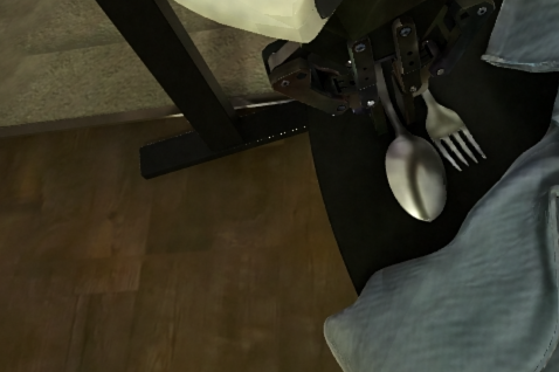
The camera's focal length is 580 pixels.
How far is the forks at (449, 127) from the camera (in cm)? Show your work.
Physical span ≈ 2.5 cm
Endpoints: (432, 140), (461, 120)
Span in pixels = √((461 - 432)² + (140 - 120)²) = 35 px
Distance from the camera = focal length · physical span / span in pixels = 580 · 2.5 / 35 = 41.4 cm
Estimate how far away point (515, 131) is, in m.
0.392
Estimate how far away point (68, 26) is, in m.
1.607
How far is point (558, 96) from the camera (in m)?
0.358
